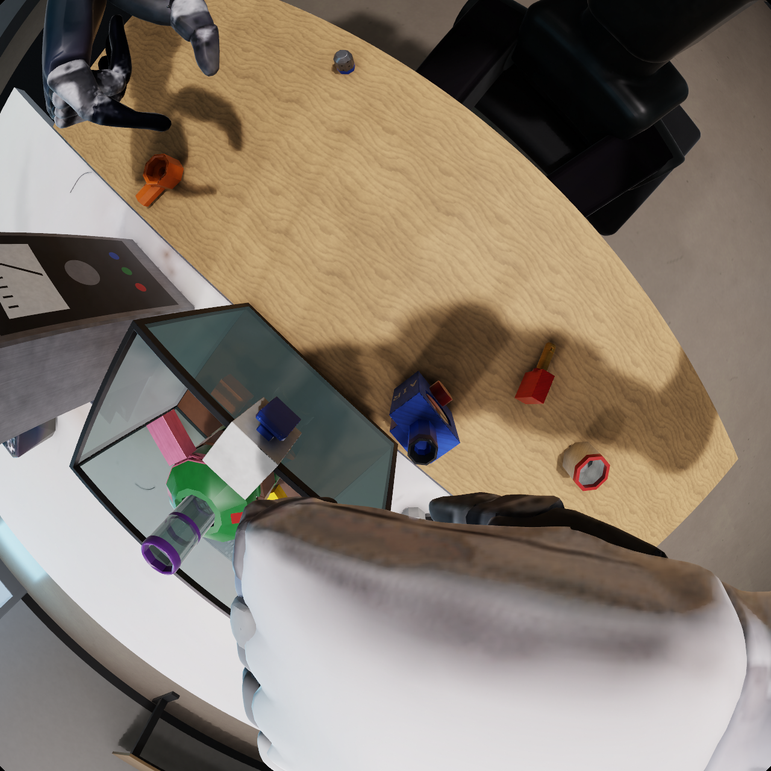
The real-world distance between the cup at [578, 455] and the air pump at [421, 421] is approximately 17.1 cm.
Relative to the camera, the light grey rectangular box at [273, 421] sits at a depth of 19.0 cm.
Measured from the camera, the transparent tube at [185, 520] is 18.0 cm away.
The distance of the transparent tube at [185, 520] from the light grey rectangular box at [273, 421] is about 7.9 cm.
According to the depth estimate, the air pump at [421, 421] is 26.4 cm from the camera.
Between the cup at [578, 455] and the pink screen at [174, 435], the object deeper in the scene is the cup.
